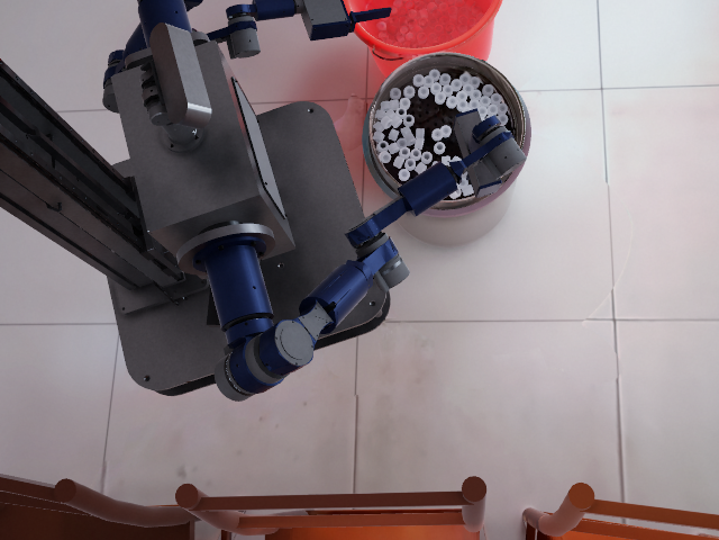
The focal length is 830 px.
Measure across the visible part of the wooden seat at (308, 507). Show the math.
Actual size ≈ 40.0 cm
Endpoints: (181, 507), (485, 507)
Size in pixels = 485 − 181 = 304 px
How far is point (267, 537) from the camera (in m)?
1.537
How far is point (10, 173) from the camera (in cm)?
110.7
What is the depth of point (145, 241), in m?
1.464
